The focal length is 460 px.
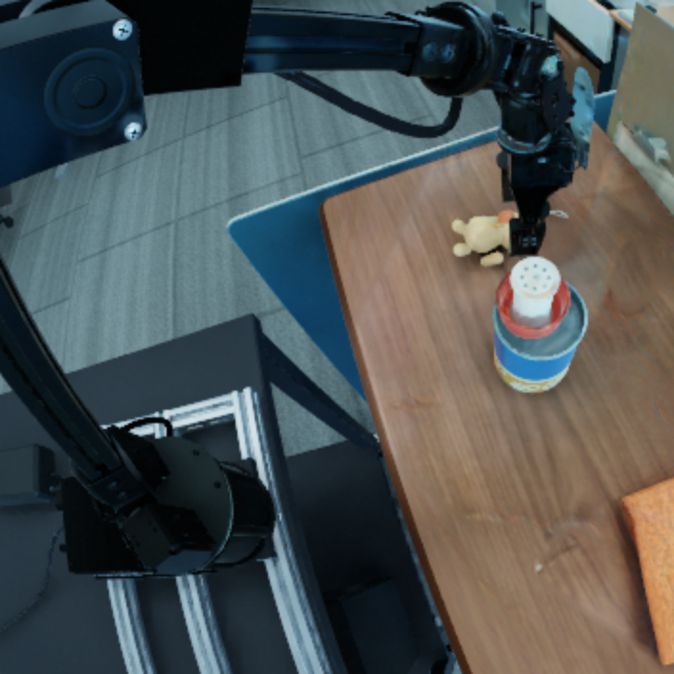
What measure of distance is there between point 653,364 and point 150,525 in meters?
0.376

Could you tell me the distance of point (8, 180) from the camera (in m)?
0.074

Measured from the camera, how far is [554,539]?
29.3cm

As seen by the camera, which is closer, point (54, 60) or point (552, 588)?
point (54, 60)

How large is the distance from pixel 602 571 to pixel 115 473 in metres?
0.315

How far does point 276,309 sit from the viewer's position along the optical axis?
1.308 m

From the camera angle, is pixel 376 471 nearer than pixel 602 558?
No

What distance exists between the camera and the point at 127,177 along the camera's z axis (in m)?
1.823

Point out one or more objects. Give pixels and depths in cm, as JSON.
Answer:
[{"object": "white cylinder", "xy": [533, 282], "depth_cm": 24.5}, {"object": "yellow toy animal", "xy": [498, 226], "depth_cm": 38.0}]

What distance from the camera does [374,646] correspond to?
545mm

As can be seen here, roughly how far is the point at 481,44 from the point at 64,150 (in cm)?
17.4

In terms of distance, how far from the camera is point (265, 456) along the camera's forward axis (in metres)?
0.398

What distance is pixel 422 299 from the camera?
0.403 m

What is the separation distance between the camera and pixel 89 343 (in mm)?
1471

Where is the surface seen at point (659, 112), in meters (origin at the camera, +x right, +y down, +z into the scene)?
(0.290, -0.194, 0.309)

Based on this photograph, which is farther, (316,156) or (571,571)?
(316,156)

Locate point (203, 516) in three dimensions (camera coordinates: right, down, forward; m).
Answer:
(-0.091, 0.122, 0.292)

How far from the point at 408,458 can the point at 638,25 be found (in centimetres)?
42.3
